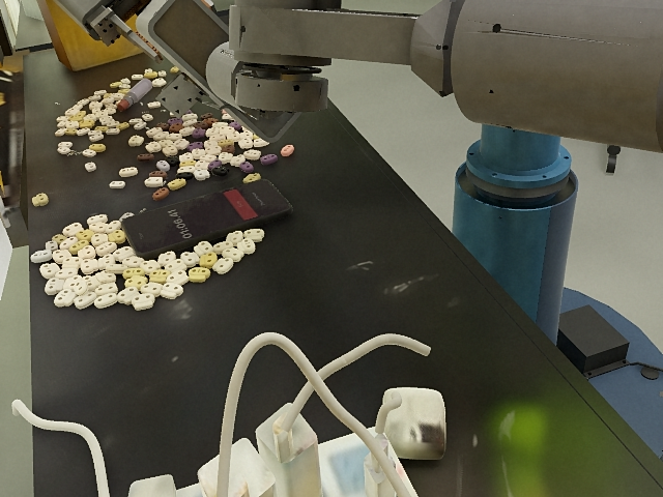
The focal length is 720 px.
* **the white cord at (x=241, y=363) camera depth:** 32.5 centimeters
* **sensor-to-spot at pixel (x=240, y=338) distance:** 58.7 centimeters
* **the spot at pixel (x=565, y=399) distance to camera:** 51.5 centimeters
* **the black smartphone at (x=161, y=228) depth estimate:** 71.2 centimeters
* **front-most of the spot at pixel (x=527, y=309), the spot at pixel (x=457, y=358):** the spot at pixel (x=457, y=358)
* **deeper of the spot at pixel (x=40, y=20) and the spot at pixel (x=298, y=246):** the spot at pixel (x=40, y=20)
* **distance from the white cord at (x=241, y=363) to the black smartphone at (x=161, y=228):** 41.4 centimeters
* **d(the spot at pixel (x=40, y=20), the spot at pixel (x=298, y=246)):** 93.2 centimeters
